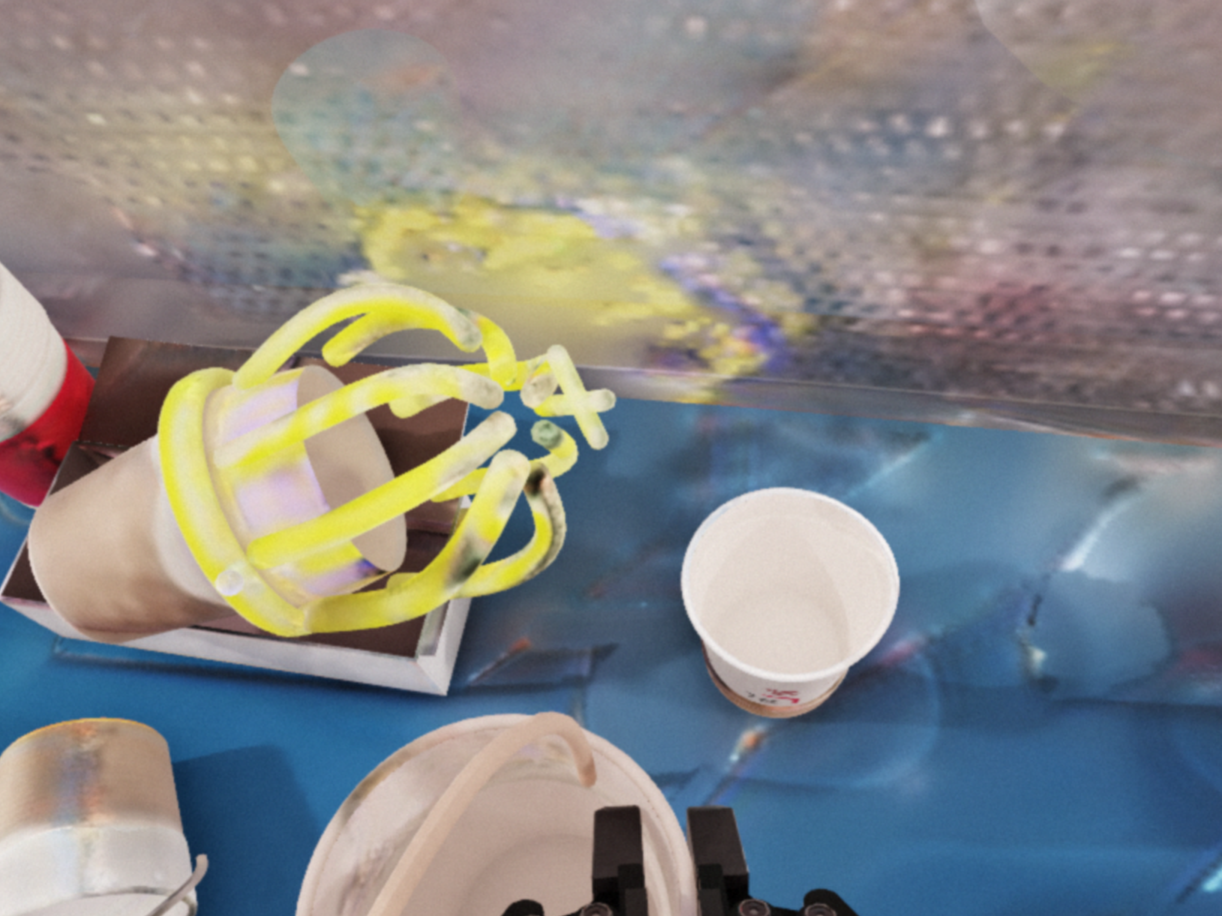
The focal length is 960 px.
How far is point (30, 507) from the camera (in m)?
0.431
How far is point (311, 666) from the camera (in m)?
0.375
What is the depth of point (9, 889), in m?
0.293
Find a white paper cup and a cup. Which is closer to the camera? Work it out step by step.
White paper cup: pixel (802, 583), depth ≈ 37.5 cm
Cup: pixel (320, 516), depth ≈ 29.2 cm
Depths: 29.2 < 37.5
Closer: cup
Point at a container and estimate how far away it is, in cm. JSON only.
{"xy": [90, 825], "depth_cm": 30.8}
